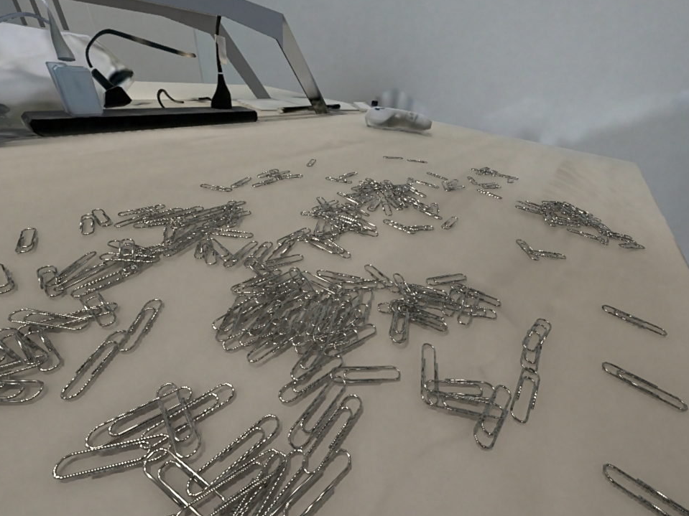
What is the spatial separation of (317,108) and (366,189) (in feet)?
1.48

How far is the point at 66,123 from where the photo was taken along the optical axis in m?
0.31

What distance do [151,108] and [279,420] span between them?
1.608 feet

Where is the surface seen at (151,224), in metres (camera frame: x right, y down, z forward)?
(-0.126, -0.022, 0.181)

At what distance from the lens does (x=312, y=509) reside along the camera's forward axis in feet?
0.24

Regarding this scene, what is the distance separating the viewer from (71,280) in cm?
13.5

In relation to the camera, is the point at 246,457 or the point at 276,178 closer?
the point at 246,457

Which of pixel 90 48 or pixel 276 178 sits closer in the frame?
pixel 276 178

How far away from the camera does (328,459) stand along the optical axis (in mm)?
84

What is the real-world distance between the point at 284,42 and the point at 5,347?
1.907 ft

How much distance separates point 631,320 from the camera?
5.85 inches

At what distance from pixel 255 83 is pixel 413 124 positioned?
45.5cm

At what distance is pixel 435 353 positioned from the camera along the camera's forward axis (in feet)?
0.39

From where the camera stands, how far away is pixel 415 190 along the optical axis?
27.7 centimetres

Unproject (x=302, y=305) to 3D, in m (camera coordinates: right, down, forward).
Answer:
(-0.020, 0.023, 0.135)

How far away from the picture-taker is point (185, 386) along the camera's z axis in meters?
0.10

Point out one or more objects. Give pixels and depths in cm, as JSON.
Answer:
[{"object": "black power strip", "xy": [195, 118], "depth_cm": 41.1}]

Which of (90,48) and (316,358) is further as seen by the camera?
(90,48)
